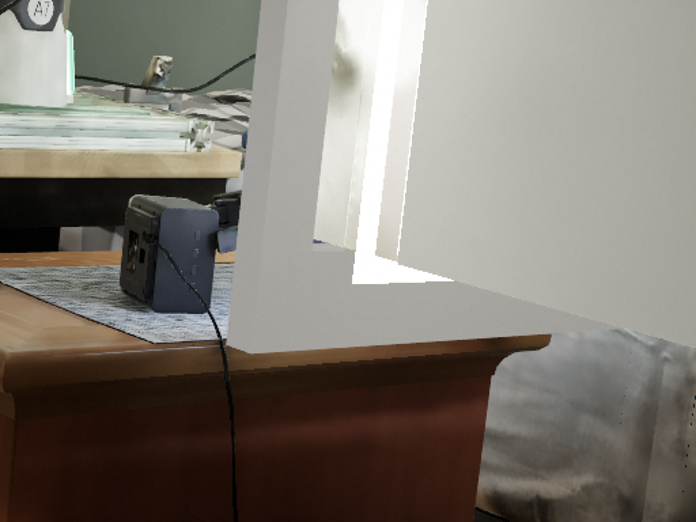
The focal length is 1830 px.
(1) What's the distance from my viewpoint to the placemat at (110, 306)? [m] Leave out the unit.
Solution: 1.69
(2) What's the distance from my viewpoint to pixel (499, 125)? [m] Leave out the unit.
Solution: 1.34
(3) What's the distance from my viewpoint to pixel (403, 212)? [m] Leave out the unit.
Solution: 1.42
(4) What's the distance from my viewpoint to pixel (494, 140)? [m] Leave out the unit.
Solution: 1.35
(5) What's the distance from my viewpoint to pixel (165, 269)? [m] Leave out the unit.
Solution: 1.68
(6) What's the distance from my viewpoint to pixel (650, 95)? [m] Leave out the unit.
Solution: 1.24
(7) Using depth, how far is pixel (650, 95) from the placemat at (110, 306)? [m] Leave out the unit.
Solution: 0.64
(8) Which of the two, pixel (609, 385) or pixel (248, 498), is further from the camera?
Solution: pixel (609, 385)
